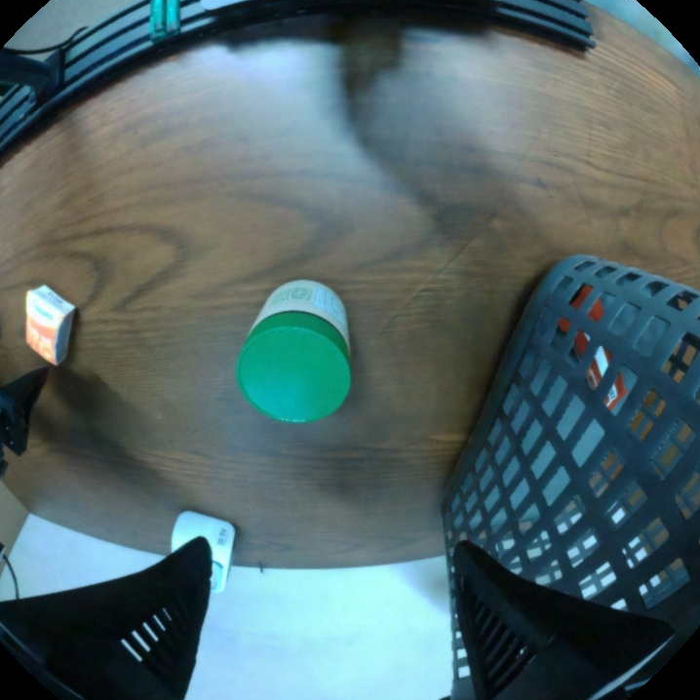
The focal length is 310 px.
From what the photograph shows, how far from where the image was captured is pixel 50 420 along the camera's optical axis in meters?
0.297

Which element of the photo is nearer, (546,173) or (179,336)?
(546,173)

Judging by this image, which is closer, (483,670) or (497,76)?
(483,670)

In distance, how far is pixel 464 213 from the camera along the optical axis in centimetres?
20.8

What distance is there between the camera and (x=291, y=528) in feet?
1.324

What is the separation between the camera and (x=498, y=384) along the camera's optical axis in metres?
0.253

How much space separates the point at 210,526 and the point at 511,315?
0.465 metres

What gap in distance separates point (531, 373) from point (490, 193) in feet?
0.454

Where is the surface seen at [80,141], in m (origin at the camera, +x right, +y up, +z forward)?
(-0.228, 0.177, 0.151)

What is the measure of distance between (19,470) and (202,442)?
610 mm

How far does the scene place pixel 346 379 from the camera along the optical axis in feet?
0.560

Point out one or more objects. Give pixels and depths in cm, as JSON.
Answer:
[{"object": "orange tissue pack", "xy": [48, 305], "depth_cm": 19.4}, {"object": "gray plastic basket", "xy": [522, 431], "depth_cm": 20.0}, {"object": "green-lidded container", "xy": [336, 317], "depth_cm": 19.1}]

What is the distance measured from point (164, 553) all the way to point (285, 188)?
2.330 feet

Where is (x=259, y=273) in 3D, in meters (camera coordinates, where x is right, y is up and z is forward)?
(-0.068, 0.058, 0.225)

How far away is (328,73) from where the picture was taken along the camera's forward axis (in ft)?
0.507

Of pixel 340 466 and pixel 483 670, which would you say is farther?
pixel 340 466

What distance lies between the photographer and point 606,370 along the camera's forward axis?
12.6 centimetres

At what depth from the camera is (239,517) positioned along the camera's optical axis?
1.272ft
